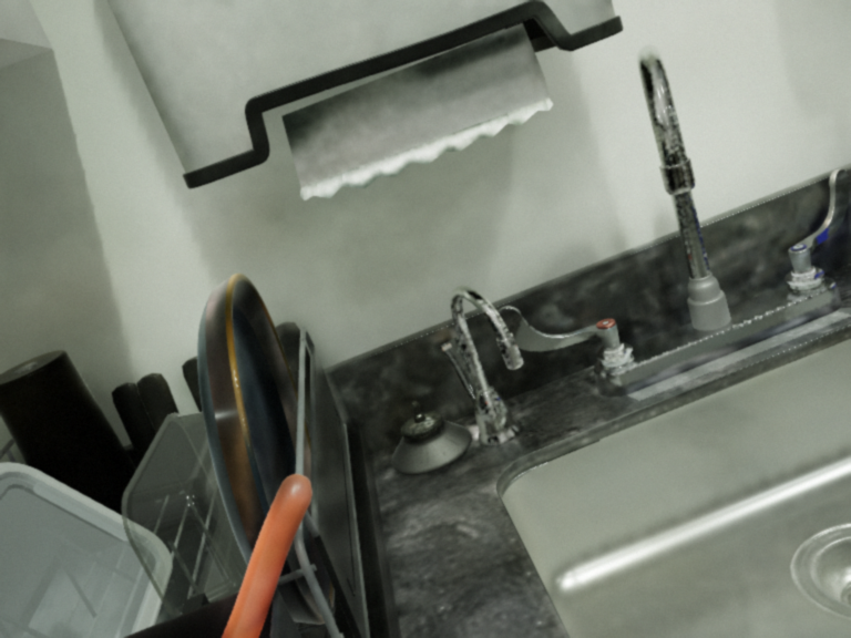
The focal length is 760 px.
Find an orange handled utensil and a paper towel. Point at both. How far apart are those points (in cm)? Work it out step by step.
Orange handled utensil: at (255, 609), depth ≈ 33.5 cm
Paper towel: at (464, 114), depth ≈ 57.8 cm
Offset across the image ≈ 30.1 cm
Depth offset = 57.8 − 33.5 = 24.3 cm
Straight-line distance = √(offset across the image² + depth offset²) = √(30.1² + 24.3²) = 38.7 cm
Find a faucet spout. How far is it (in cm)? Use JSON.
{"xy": [668, 142], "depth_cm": 55.8}
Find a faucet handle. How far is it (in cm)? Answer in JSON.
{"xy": [516, 327], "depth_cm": 73.4}
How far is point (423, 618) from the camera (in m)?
0.53
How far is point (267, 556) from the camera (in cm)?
33.7
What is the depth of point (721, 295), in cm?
72.7
